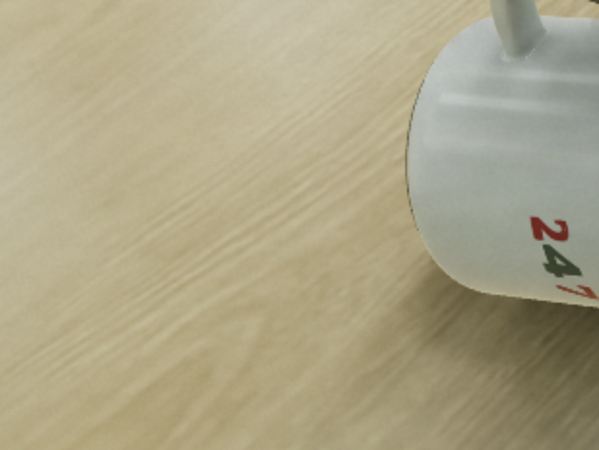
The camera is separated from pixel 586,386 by 39 cm.
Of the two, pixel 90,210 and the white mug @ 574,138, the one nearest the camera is the white mug @ 574,138.
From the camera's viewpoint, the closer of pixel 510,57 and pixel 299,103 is pixel 510,57.
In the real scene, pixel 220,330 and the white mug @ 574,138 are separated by 16 cm, point to point.
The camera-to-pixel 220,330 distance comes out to 43 cm.
